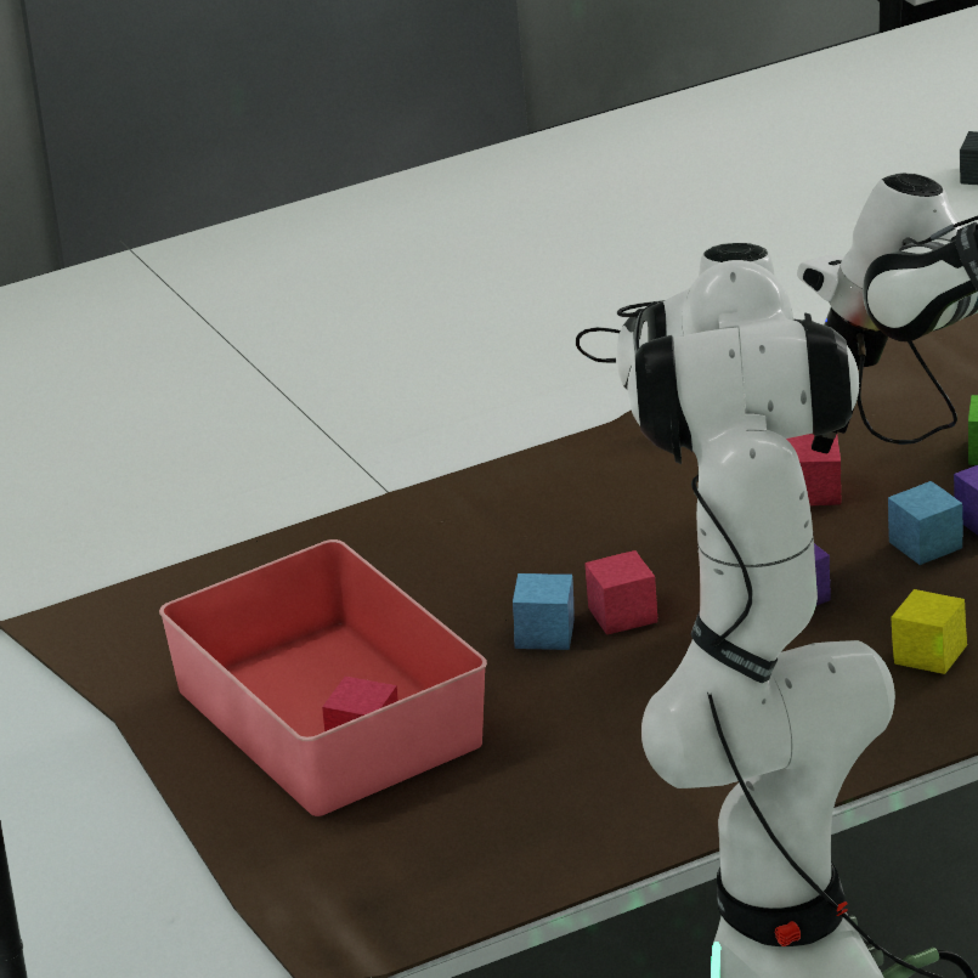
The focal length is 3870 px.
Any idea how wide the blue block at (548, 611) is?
0.07 m.

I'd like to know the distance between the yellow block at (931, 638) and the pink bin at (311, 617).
0.70 m.

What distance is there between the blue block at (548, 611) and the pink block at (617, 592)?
0.08 m.

